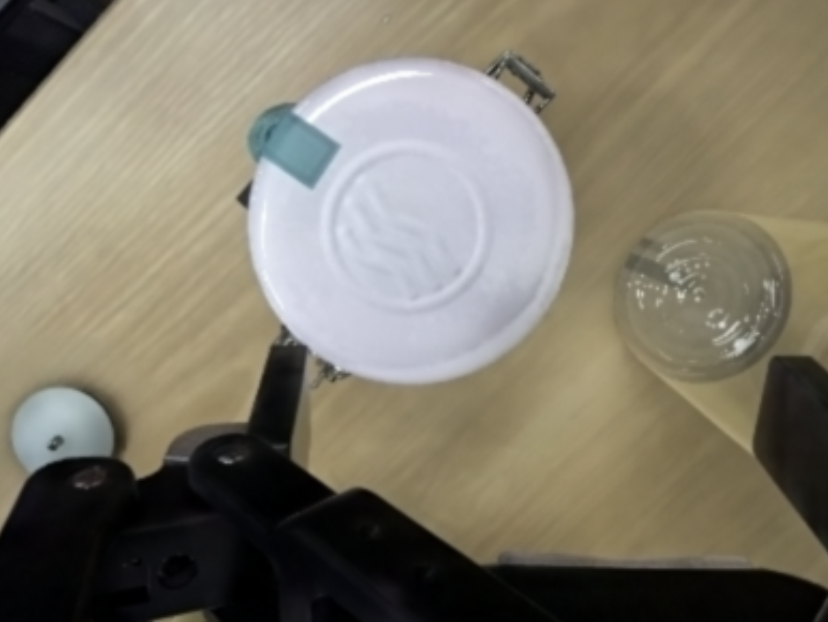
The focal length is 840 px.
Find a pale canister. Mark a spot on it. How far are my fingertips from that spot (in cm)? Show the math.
Where the fingertips would meet: at (524, 362), depth: about 17.3 cm
Pale canister: at (365, 247), depth: about 23.9 cm
Ahead = object depth - fingertip depth = 23.9 - 17.3 = 6.6 cm
Right of the fingertips: about -3.2 cm
Down from the fingertips: about -2.9 cm
Distance = sqrt(ahead^2 + right^2 + down^2) = sqrt(6.6^2 + (-3.2)^2 + (-2.9)^2) = 7.9 cm
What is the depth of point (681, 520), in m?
0.432
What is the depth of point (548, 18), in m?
0.392
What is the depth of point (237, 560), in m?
0.116
